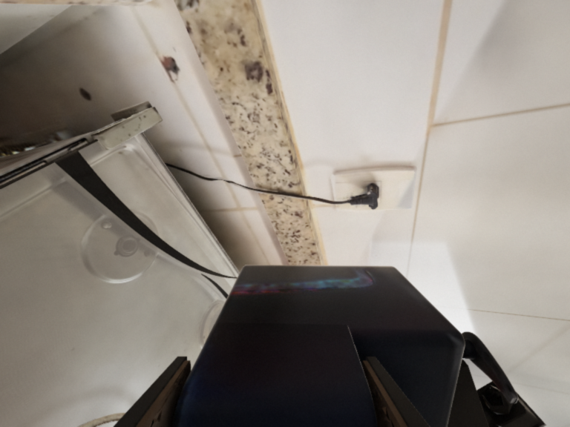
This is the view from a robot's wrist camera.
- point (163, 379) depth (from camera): 0.078 m
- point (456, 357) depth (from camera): 0.101 m
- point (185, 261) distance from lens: 0.335 m
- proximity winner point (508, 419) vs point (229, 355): point (229, 355)
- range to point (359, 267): 0.166 m
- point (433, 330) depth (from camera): 0.103 m
